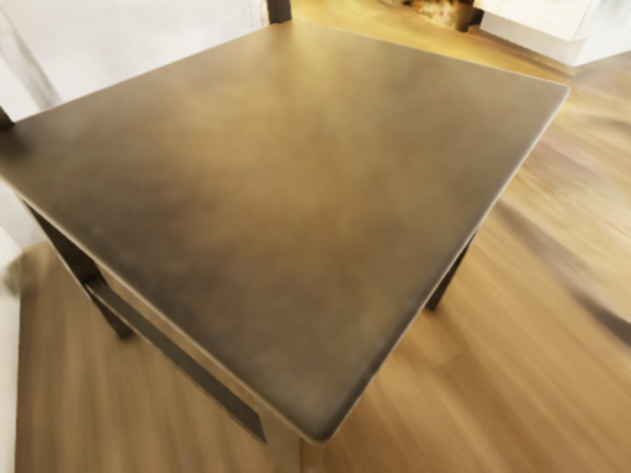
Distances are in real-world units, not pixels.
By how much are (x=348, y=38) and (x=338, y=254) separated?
1.199 feet

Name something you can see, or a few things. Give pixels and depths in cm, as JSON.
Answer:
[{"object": "chair", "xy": [280, 163], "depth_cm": 28.9}]

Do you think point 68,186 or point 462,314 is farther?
point 462,314

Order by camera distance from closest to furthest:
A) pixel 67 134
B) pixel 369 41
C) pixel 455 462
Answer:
pixel 67 134 < pixel 369 41 < pixel 455 462

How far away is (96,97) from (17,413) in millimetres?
527

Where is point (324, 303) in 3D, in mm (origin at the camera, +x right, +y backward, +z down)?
(5, -201, 37)

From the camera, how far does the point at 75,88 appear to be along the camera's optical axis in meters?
0.655

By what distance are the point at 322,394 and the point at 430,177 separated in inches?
7.11

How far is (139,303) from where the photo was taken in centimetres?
70.6

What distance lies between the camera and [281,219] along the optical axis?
0.246 m

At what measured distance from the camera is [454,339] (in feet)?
2.137

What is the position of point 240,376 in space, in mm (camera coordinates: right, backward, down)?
(-36, -178, 68)

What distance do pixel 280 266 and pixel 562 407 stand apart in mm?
596

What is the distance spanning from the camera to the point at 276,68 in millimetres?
411

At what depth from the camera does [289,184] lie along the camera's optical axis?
0.272 metres

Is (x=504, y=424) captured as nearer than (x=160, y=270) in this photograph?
No

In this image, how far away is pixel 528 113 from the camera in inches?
13.42

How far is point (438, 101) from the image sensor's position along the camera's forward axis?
358mm
